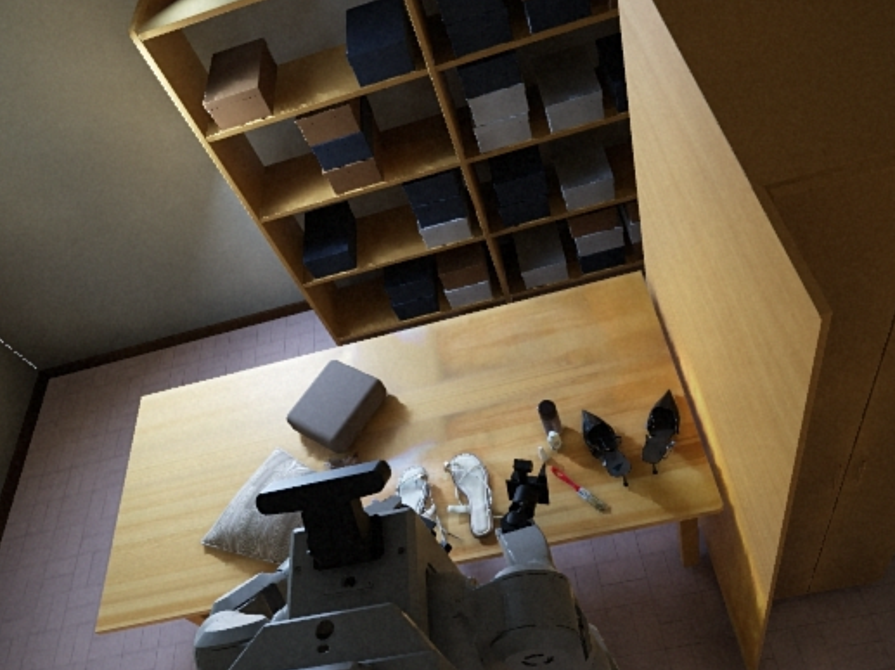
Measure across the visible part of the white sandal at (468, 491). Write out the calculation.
Actual size ≈ 24.3 cm
Edge pixels: (464, 453), (474, 538)
Size in pixels = √((474 - 464)² + (538 - 453)²) = 86 px
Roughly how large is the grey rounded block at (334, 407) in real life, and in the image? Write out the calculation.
Actual size ≈ 25.3 cm
Edge pixels: (311, 439), (361, 371)
Size in pixels = √((361 - 311)² + (439 - 371)²) = 84 px
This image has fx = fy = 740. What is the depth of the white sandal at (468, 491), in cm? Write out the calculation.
Distance from the camera = focal length × actual size / size in pixels = 740 × 24.3 / 86 = 209.1 cm
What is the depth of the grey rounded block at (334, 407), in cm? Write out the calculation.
Distance from the camera = focal length × actual size / size in pixels = 740 × 25.3 / 84 = 222.9 cm
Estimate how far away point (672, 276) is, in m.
1.82
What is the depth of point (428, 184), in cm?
276.0
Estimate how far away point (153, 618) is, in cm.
205.1
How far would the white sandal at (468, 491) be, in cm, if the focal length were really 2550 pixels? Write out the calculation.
Distance from the camera = focal length × actual size / size in pixels = 2550 × 24.3 / 86 = 720.5 cm
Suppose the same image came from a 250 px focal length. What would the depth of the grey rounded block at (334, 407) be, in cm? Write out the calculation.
Distance from the camera = focal length × actual size / size in pixels = 250 × 25.3 / 84 = 75.3 cm
